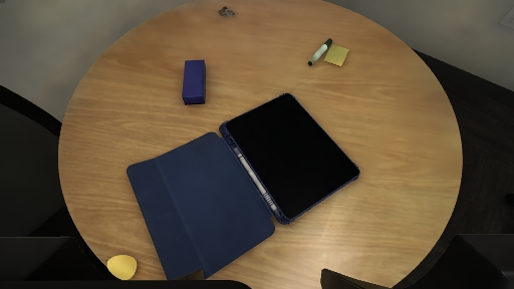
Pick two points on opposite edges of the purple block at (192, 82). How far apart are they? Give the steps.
Real size ≈ 5.5 cm
Endpoints: (182, 82), (205, 82)
Size in the image = 205 - 182 = 23 px
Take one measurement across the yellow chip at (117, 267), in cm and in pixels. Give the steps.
Real size ≈ 4.7 cm
Endpoints: (107, 267), (136, 267)
Size in the image = 136 - 107 = 29 px
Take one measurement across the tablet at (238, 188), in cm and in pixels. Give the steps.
Real size ≈ 39.8 cm
Endpoints: (148, 231), (336, 143)
Size in the image = sqrt((336 - 148)^2 + (231 - 143)^2) = 208 px
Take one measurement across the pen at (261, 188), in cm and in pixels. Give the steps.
Real size ≈ 16.6 cm
Endpoints: (234, 147), (279, 216)
Size in the image = sqrt((279 - 234)^2 + (216 - 147)^2) = 82 px
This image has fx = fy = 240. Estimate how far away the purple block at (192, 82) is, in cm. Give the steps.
Depth = focal length * real size / size in the image = 240 * 5.5 / 23 = 57.4 cm
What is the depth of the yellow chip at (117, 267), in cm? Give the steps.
Depth = focal length * real size / size in the image = 240 * 4.7 / 29 = 38.9 cm
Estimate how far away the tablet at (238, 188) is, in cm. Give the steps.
Depth = focal length * real size / size in the image = 240 * 39.8 / 208 = 45.9 cm
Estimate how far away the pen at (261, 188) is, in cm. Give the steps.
Depth = focal length * real size / size in the image = 240 * 16.6 / 82 = 48.6 cm
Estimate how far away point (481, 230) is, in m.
1.12
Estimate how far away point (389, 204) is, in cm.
45.7
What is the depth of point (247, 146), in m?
0.51
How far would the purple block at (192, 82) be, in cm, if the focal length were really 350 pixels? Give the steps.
Depth = focal length * real size / size in the image = 350 * 5.5 / 23 = 83.7 cm
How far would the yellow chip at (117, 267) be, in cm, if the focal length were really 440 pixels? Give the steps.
Depth = focal length * real size / size in the image = 440 * 4.7 / 29 = 71.3 cm
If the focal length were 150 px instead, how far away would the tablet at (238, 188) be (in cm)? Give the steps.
Depth = focal length * real size / size in the image = 150 * 39.8 / 208 = 28.7 cm
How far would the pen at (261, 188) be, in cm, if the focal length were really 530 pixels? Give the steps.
Depth = focal length * real size / size in the image = 530 * 16.6 / 82 = 107.3 cm
